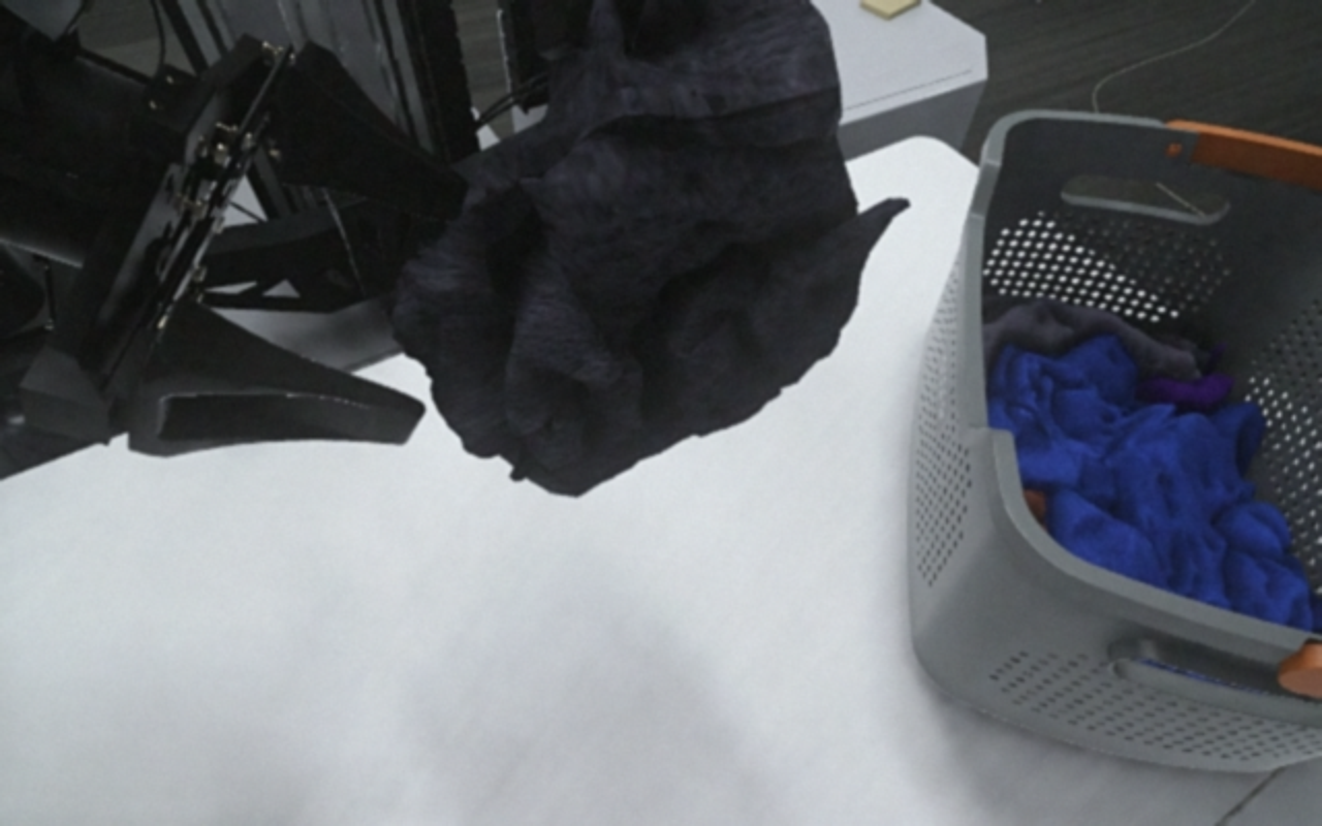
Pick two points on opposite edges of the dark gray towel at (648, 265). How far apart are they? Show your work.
Real size: about 16.4 cm
Edge pixels: (508, 462), (824, 18)
Size in pixels = sqrt((824 - 508)^2 + (462 - 18)^2) = 545 px
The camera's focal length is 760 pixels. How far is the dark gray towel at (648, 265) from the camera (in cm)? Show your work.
Depth = focal length * real size / size in pixels = 760 * 16.4 / 545 = 22.9 cm
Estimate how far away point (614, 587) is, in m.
0.51
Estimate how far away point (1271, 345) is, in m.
0.56
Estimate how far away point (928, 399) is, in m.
0.54
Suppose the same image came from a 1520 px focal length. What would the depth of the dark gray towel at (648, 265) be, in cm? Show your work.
Depth = focal length * real size / size in pixels = 1520 * 16.4 / 545 = 45.7 cm
